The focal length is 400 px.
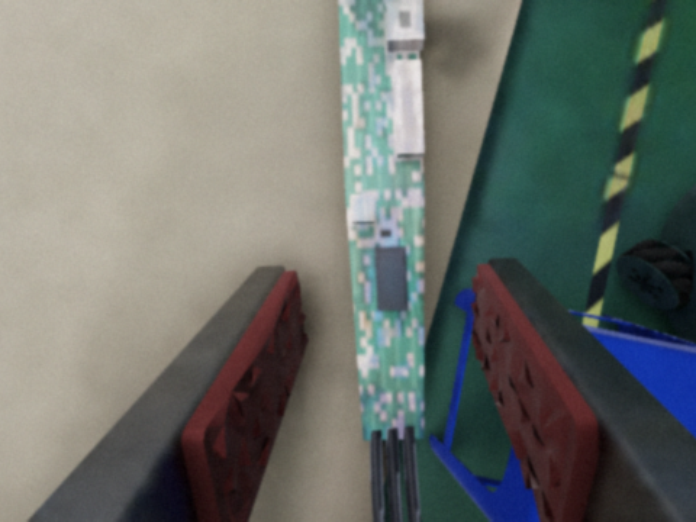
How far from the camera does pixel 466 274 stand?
2.836 ft

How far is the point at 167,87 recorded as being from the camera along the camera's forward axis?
8.7cm

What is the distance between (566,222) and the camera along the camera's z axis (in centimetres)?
84.9

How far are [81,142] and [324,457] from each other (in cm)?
8.0

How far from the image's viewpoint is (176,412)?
3.8 centimetres

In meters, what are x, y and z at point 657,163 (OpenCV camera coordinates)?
(0.710, -0.224, 0.837)

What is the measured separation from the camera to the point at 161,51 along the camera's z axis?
0.088 meters

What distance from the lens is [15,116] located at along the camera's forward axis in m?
0.090

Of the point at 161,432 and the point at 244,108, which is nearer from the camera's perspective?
the point at 161,432

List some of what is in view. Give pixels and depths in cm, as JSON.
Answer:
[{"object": "green circuit board", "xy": [398, 286], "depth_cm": 7.1}]

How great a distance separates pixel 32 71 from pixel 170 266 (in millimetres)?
52

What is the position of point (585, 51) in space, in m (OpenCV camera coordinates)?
(0.561, -0.495, 0.881)

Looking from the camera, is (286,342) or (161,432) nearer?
(161,432)

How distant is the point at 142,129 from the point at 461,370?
72.1 cm

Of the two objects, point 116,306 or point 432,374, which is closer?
point 116,306

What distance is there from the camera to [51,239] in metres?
0.086

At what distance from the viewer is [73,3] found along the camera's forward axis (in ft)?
0.298

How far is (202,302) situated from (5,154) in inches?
2.05
